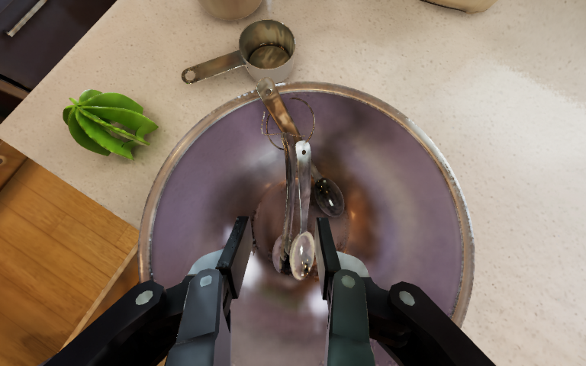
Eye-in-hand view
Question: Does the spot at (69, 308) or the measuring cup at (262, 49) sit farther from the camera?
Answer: the spot at (69, 308)

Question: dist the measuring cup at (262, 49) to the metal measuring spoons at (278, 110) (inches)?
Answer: 5.3 inches

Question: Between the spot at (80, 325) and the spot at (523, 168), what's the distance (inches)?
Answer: 28.5 inches

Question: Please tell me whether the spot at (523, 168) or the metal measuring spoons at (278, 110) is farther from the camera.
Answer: the spot at (523, 168)

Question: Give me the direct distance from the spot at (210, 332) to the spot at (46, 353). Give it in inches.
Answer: 66.5 inches

